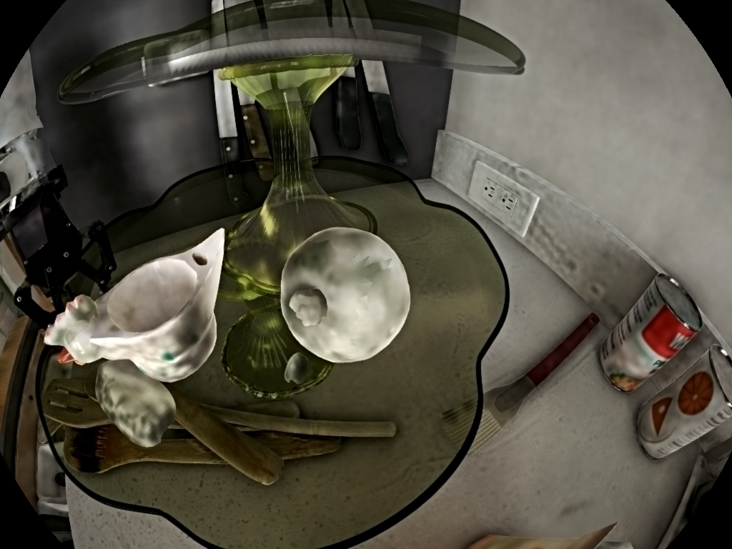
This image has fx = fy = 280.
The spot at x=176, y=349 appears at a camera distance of 82 mm.
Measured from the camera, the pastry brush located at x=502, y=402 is 198 mm away.
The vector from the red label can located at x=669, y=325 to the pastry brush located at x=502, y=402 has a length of 178 mm.
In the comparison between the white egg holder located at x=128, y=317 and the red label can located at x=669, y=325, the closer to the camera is the white egg holder.
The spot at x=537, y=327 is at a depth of 268 mm.
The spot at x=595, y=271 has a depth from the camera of 271 mm.
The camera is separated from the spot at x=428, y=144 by 479 mm.
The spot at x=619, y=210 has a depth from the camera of 235 mm.
